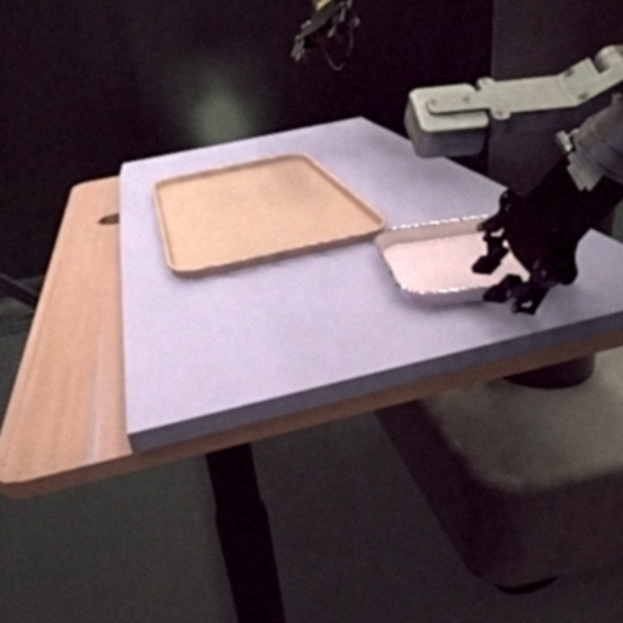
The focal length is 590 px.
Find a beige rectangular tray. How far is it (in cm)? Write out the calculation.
Position in the image: (310, 204)
Edges: (161, 232), (356, 193)
Size in the image = √((356 − 161)² + (232 − 193)²) = 199 px
Actual size ≈ 26.5 cm
Distance = focal length × actual size ÷ size in the image = 590 × 26.5 ÷ 199 = 78.6 cm
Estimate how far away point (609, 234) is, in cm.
83.8
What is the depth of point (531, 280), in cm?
45.2
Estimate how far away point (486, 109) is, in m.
0.359
